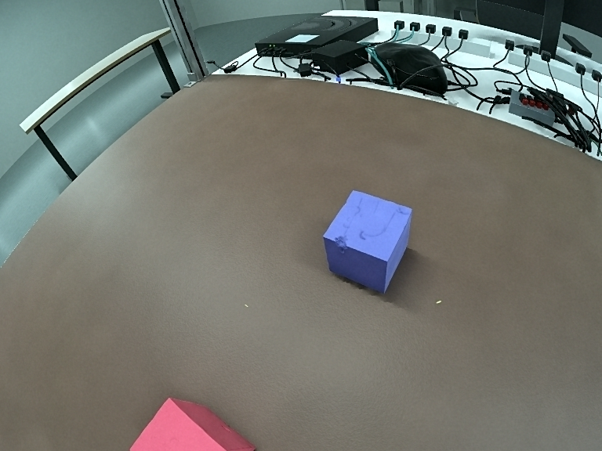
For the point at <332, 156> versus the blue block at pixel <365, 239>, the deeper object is the point at <332, 156>.
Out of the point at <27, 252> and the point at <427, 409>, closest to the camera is the point at <427, 409>.
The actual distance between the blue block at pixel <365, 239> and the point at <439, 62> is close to 50 cm.
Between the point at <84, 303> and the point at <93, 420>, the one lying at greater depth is the point at <84, 303>.
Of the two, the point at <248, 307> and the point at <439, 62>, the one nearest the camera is the point at <248, 307>.
